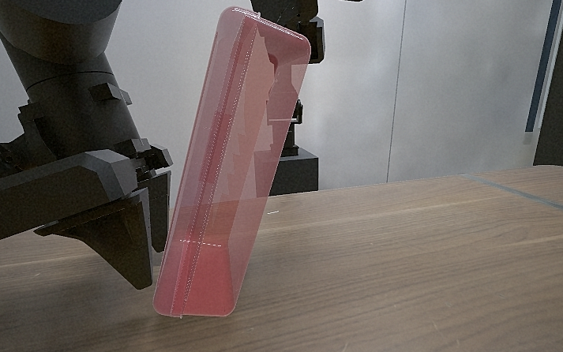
is the point at column 388, row 243 behind the translucent pink container at column 215, row 260 depth-wise
(yes/no) -> Yes
Report the point-to-point distance between the translucent pink container at column 215, row 260 and the point at column 278, row 319. (Unit: centimeters) Leave out the unit. -> 6.6
Which is closer: the point at column 365, row 255, the point at column 459, row 350? -> point at column 459, row 350
Is the point at column 355, row 343 more distant from the camera than 29 cm? (yes/no) -> No
What is the depth value of the point at column 439, row 230 (centimeters)? Leave out the unit. -> 32.4
